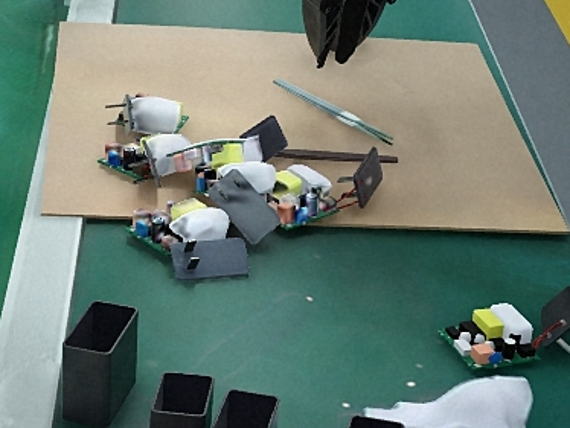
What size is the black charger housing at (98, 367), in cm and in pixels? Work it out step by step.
Real span ≈ 7.5 cm
Opposite edges: (97, 426), (101, 301)
Span in the image = √((101 − 97)² + (426 − 301)²) = 125 px
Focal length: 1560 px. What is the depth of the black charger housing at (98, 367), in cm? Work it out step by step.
Distance = focal length × real span ÷ span in the image = 1560 × 7.5 ÷ 125 = 93.6 cm
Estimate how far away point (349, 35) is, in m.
1.263
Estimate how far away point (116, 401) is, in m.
0.885
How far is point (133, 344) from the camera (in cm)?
90.0
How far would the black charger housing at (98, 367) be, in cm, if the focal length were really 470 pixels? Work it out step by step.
Distance = focal length × real span ÷ span in the image = 470 × 7.5 ÷ 125 = 28.2 cm
